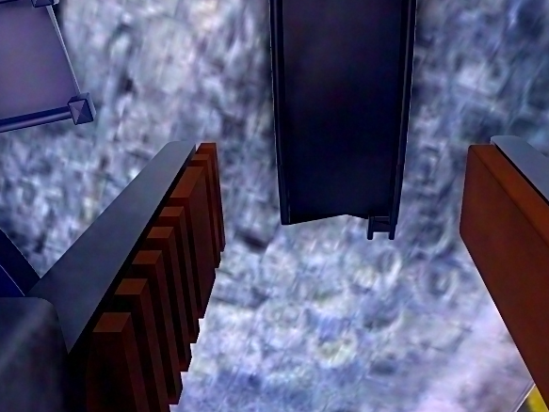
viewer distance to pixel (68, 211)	91 mm
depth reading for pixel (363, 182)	80 mm
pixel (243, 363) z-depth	105 mm
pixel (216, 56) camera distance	75 mm
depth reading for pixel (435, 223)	86 mm
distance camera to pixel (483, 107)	76 mm
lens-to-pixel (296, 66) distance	69 mm
